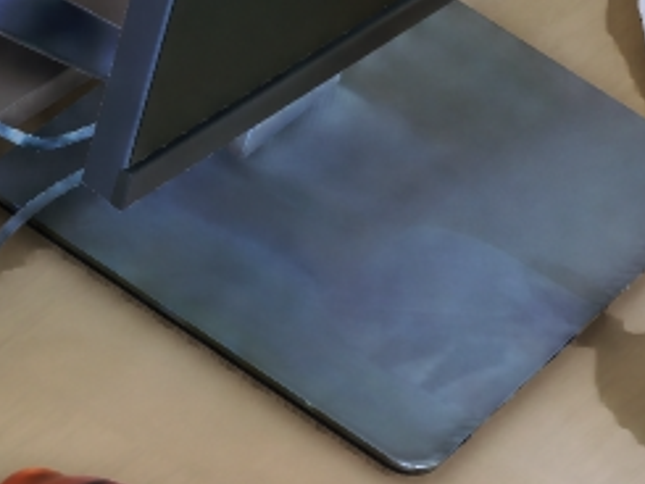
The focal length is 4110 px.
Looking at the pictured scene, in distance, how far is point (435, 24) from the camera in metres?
1.662

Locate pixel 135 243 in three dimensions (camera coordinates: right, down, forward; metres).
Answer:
(-0.069, 0.000, 1.515)

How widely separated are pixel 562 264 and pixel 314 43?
0.874 ft

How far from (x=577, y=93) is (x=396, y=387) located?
209mm

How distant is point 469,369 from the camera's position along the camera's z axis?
1514 mm

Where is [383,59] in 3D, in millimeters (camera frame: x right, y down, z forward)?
(24, -73, 1636)

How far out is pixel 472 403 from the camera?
1.501m

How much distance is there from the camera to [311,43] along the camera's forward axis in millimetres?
1333

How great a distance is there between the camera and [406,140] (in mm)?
1602

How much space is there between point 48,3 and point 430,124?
0.165m

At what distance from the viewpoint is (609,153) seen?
5.350ft

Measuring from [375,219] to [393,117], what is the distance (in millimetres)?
64

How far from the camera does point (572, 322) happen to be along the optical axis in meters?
1.549

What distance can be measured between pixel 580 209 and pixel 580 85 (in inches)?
3.02

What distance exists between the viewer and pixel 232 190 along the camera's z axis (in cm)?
155.2

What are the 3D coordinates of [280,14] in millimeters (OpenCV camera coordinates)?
(-13, -72, 1298)

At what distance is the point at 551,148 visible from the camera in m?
1.623

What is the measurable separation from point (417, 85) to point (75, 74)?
14.4cm
